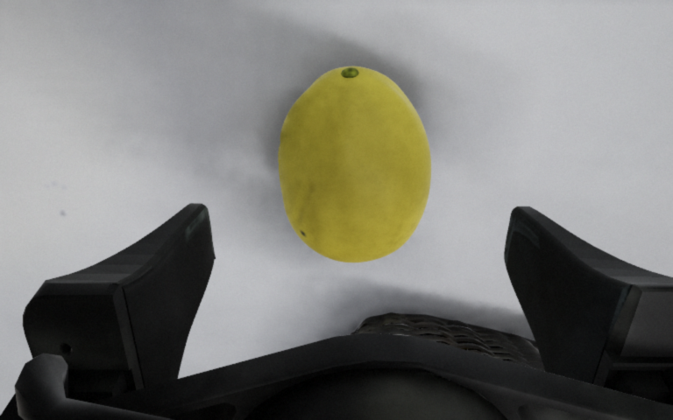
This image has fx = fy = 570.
Tell me how far it is between point x=485, y=140 and the lemon located at x=346, y=164. Measure in metres. Return JSON. -> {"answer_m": 0.092}
Is the lemon located at x=346, y=164 further away from the camera than point x=510, y=185? Return JSON. -> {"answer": false}
distance from camera to point x=292, y=399, in metres? Return JSON. -> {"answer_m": 0.096}
What's the camera's distance to point x=485, y=140, in metres? Return JSON. -> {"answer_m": 0.263}
Which of point x=440, y=366 and point x=218, y=127 is the camera farther from? Return JSON. -> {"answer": "point x=218, y=127"}
